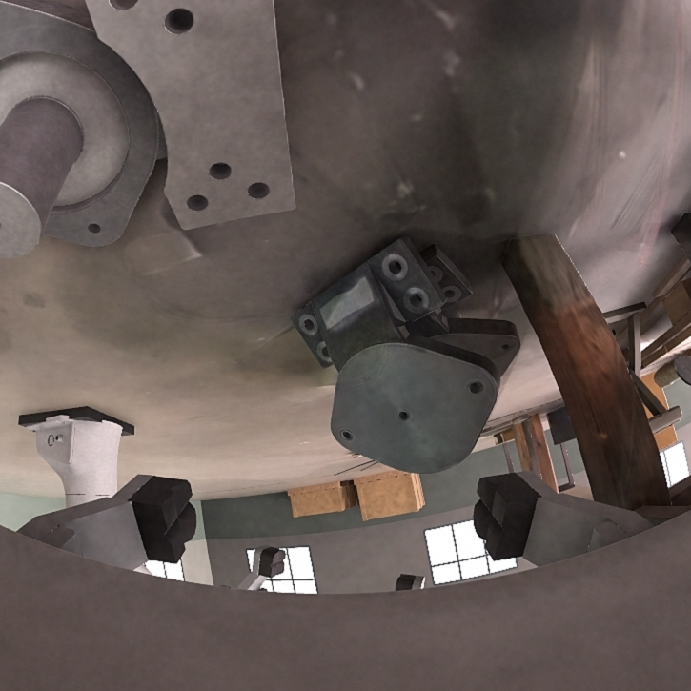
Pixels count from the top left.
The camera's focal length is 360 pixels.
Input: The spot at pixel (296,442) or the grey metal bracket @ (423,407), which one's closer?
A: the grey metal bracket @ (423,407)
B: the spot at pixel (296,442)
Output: A
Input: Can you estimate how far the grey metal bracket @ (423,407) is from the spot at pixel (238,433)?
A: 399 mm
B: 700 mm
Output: B
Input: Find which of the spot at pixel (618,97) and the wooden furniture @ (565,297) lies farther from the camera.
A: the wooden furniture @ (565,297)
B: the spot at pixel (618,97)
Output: A
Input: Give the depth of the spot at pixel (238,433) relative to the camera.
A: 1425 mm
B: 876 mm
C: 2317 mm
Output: B
